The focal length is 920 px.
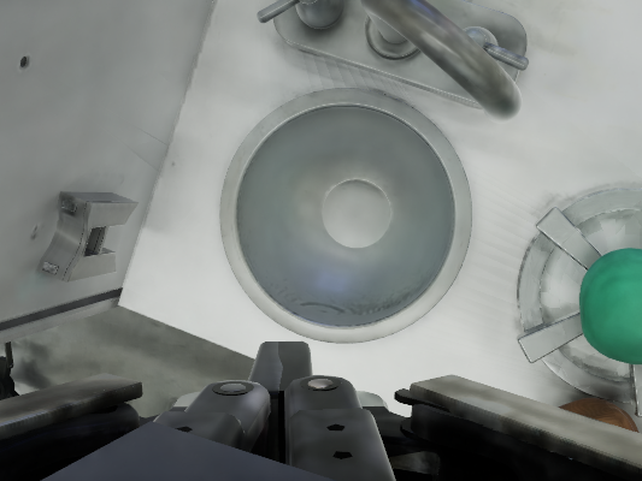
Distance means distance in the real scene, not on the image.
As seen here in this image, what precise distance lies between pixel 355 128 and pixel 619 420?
0.830 ft

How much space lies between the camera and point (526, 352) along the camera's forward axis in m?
0.552

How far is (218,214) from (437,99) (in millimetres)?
162

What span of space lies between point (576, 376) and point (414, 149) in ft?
0.589

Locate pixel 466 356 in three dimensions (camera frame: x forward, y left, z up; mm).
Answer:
(586, -93, -74)

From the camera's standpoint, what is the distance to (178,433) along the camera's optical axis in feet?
0.210

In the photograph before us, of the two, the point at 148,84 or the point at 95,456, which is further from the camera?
the point at 148,84

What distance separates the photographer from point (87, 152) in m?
0.496

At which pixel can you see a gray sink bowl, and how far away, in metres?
(345, 247), 0.657 metres

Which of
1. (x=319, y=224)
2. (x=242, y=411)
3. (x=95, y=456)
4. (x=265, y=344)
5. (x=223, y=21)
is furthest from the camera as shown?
(x=319, y=224)

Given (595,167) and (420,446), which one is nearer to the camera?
(420,446)

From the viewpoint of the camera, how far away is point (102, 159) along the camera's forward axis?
0.520 metres

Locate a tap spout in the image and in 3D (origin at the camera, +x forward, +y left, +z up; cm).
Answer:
(494, 85), at (42.6, -8.1, 7.2)

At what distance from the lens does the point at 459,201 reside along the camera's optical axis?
1.894 ft

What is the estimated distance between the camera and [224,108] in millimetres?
605

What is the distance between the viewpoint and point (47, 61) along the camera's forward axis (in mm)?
421

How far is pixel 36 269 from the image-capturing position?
48.6 cm

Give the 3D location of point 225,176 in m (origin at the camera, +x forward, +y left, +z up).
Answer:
(0.604, 0.063, 0.043)

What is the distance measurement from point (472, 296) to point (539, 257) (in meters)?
0.049
